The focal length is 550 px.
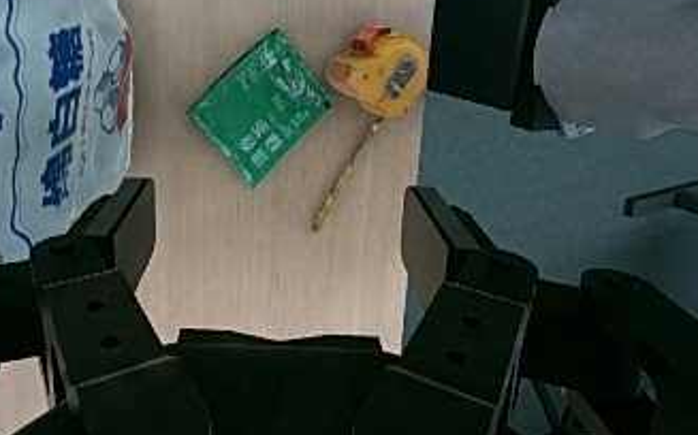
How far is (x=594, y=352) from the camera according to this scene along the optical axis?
112mm

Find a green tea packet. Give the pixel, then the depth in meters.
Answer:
(265, 84), 0.403 meters

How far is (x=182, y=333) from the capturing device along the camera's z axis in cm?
8.8

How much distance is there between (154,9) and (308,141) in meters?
0.170

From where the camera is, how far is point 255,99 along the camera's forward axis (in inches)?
15.84

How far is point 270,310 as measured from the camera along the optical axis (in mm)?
503

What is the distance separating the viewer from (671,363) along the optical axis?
9.3cm

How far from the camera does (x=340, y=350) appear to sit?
88 mm

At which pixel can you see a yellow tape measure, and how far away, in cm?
[374,67], 42.1 cm

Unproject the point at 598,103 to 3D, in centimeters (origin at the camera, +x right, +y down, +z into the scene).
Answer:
(22.0, -11.4, 54.4)

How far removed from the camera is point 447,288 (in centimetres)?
9.4

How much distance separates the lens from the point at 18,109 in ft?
0.648

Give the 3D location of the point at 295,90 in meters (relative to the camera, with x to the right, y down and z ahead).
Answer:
(-0.046, -0.103, 0.422)

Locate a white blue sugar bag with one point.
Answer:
(69, 39)
